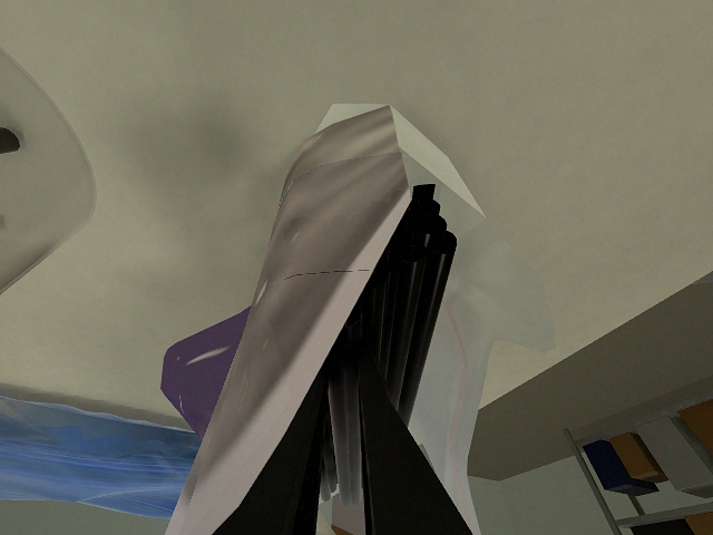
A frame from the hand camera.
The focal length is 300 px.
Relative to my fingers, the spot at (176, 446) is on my left.
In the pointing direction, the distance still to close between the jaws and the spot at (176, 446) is 1.1 inches.
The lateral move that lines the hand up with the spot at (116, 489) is 9.0 inches left.
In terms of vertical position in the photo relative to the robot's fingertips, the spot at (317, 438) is further down.
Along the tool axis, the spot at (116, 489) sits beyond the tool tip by 0.4 inches.
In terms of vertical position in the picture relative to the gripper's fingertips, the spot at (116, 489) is further down.
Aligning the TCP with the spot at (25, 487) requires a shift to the left.
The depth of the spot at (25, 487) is 11.1 inches.
